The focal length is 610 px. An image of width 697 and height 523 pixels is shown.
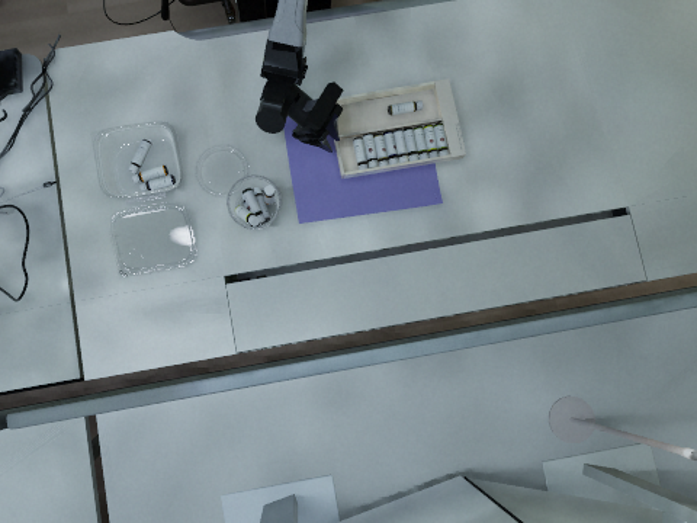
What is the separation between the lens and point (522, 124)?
4.757 feet

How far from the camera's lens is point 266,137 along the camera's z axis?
4.576 feet

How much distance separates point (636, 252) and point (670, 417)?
365 millimetres

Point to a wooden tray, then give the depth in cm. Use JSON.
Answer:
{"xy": [436, 108], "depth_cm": 143.5}

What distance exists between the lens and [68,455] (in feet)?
4.147

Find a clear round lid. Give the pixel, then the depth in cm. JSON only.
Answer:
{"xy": [214, 182], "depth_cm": 136.7}

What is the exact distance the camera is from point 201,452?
1.289 metres

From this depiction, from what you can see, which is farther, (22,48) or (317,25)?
(22,48)

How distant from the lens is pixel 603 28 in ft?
4.920

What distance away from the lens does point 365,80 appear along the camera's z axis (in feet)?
4.701

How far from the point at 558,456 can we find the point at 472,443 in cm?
18.5

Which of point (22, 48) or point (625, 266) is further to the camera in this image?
point (22, 48)

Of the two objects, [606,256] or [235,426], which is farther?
[606,256]

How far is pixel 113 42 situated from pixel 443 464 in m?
1.204

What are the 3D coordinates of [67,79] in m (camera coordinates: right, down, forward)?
(-0.648, -0.421, 1.374)

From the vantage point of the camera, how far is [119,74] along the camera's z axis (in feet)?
4.546

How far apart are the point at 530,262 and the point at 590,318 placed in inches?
17.03

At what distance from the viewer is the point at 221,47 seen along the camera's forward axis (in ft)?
4.643

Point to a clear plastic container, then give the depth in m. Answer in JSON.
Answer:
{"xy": [154, 234], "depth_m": 1.317}

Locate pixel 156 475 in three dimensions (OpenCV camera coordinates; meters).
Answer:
(-0.407, 0.454, 1.274)
